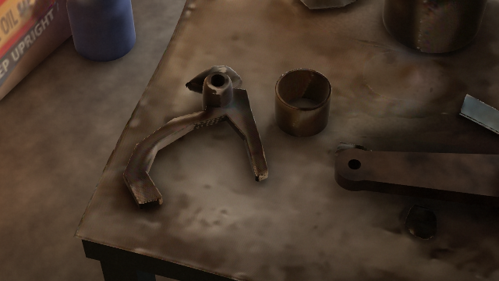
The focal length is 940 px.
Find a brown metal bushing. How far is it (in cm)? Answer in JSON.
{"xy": [316, 121], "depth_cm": 99.1}
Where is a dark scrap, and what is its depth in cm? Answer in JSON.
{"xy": [422, 217], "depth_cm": 93.3}
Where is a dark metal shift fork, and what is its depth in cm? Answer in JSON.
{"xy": [220, 97], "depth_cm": 98.9}
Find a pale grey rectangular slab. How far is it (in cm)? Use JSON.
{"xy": [483, 118], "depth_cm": 101.6}
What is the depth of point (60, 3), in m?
1.620
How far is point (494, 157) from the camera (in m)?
0.940
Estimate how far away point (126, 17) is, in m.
1.612
